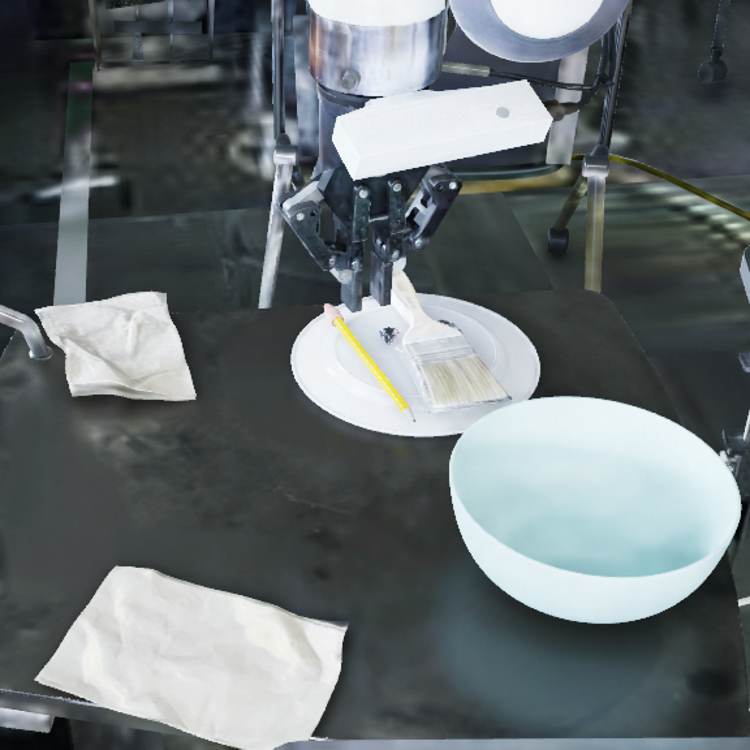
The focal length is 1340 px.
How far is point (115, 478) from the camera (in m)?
0.937
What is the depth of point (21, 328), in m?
1.041
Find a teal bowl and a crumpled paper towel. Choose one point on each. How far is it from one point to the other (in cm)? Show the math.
Teal bowl: at (577, 505), depth ≈ 88.7 cm
Crumpled paper towel: at (120, 647), depth ≈ 80.1 cm
Difference across the image ≈ 30.7 cm
Depth difference = 88.7 - 80.1 = 8.6 cm
Distance = √(difference across the image² + depth difference²) = √(30.7² + 8.6²) = 31.9 cm
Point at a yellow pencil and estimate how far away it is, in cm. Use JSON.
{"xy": [362, 353], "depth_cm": 101.4}
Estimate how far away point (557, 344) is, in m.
1.050
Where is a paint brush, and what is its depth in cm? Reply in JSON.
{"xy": [426, 349], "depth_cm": 100.4}
